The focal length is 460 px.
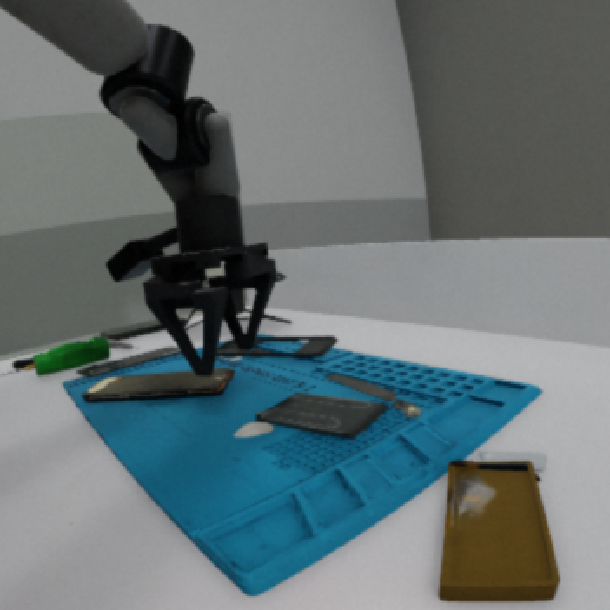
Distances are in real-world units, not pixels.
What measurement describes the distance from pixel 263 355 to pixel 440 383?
22.8 cm

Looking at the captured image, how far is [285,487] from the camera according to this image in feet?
0.829

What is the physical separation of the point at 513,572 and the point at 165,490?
0.660ft

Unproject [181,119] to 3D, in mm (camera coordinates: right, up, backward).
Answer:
(-90, 140, -315)

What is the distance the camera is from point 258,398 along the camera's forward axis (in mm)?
412

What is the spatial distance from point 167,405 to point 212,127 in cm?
25.4

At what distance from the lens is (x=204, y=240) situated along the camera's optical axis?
361 millimetres

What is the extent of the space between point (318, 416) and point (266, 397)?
8.3 cm

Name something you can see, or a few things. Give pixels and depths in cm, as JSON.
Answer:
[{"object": "brownish-gold container", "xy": [504, 550], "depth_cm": 16.8}, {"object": "grey phone screen", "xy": [117, 388], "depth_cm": 45.3}, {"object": "blue repair mat", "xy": [193, 456], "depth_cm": 30.2}, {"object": "grey phone battery", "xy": [357, 414], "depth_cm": 34.0}]

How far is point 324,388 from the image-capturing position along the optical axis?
0.421 meters

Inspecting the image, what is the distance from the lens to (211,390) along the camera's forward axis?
427mm

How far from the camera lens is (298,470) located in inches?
10.73

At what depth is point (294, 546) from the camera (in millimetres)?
191

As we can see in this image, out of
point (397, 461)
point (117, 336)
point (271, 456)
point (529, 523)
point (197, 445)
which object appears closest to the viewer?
point (529, 523)

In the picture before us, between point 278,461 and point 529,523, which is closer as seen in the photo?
point 529,523

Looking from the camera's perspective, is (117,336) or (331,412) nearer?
(331,412)

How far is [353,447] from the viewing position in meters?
0.299

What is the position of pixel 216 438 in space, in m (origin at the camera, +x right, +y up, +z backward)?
(-0.066, -0.101, -0.330)
